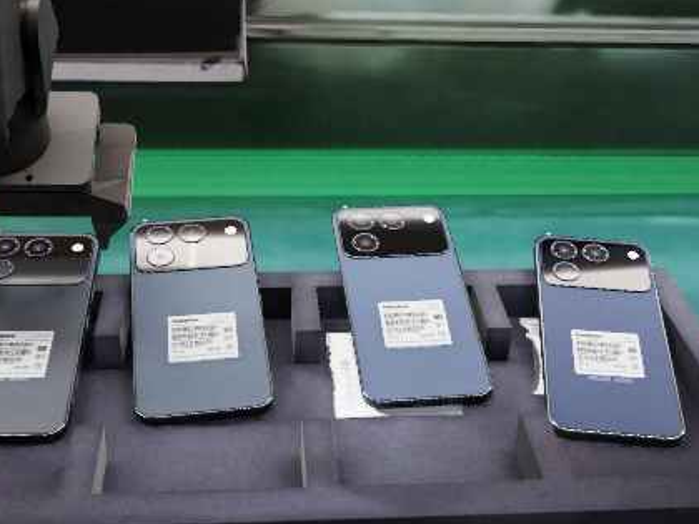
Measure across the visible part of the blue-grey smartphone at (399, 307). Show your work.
True span ≈ 7.8 cm
Edges: (348, 316), (469, 295)
Span in pixels = √((469 - 348)² + (316 - 295)²) = 123 px
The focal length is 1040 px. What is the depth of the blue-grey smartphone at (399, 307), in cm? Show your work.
Depth = focal length · true span / span in pixels = 1040 · 7.8 / 123 = 66.0 cm
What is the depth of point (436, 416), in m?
0.590
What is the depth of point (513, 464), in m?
0.557
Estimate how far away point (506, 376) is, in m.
0.627
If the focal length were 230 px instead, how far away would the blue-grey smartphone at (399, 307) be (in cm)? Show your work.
Depth = focal length · true span / span in pixels = 230 · 7.8 / 123 = 14.6 cm
